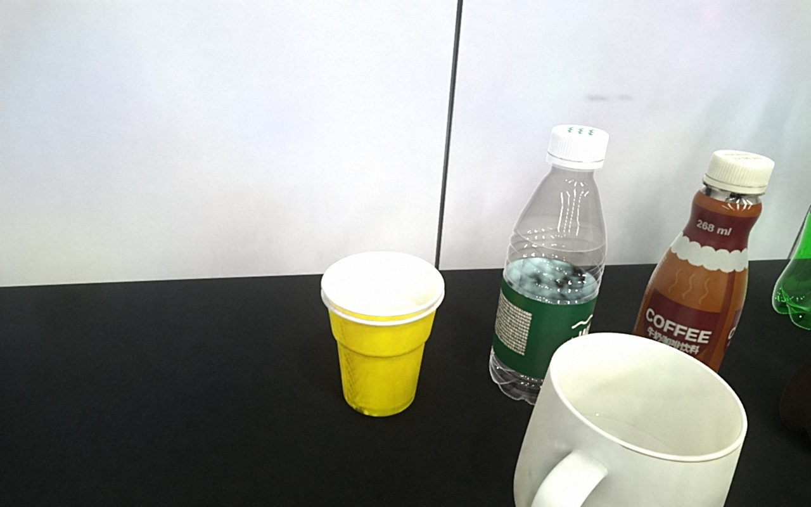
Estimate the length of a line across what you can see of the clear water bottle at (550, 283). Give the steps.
True span ≈ 17.8 cm
Endpoints: (528, 402), (581, 126)
Span in pixels = sqrt((581 - 528)^2 + (402 - 126)^2) = 281 px
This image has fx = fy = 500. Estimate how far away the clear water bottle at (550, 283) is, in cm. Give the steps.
Distance = focal length * true span / span in pixels = 500 * 17.8 / 281 = 31.7 cm
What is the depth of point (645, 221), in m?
0.518
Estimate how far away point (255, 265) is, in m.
0.473
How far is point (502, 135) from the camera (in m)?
0.452
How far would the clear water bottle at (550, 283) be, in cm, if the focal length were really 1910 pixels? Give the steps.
Distance = focal length * true span / span in pixels = 1910 * 17.8 / 281 = 121.0 cm
